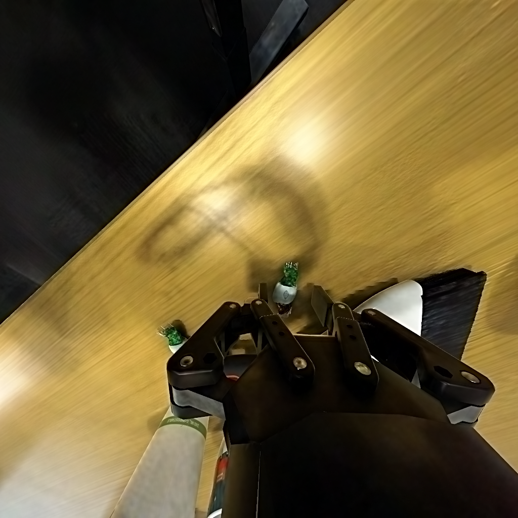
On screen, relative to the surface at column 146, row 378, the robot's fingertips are higher.
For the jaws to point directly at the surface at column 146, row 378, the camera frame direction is down.
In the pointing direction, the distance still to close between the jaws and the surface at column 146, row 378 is 0.020 m.
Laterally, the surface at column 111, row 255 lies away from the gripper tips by 0.180 m to the left.
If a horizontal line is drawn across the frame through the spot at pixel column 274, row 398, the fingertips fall above it.
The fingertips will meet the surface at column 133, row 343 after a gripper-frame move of 0.189 m to the left, 0.082 m down and 0.015 m forward.
